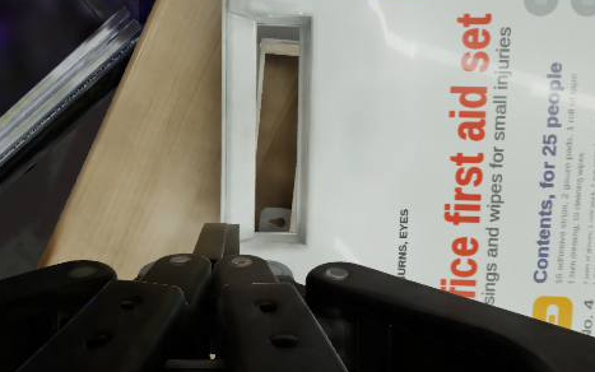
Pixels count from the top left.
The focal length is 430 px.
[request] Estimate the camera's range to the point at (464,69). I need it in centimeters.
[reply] Approximately 19.8 cm
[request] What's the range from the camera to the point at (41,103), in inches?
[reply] Approximately 13.3 in
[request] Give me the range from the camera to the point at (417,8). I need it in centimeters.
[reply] Approximately 19.2 cm
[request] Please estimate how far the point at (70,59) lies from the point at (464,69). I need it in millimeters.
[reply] Approximately 296 mm
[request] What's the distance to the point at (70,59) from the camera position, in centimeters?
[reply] Approximately 32.6 cm
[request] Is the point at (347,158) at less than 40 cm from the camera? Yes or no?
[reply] Yes
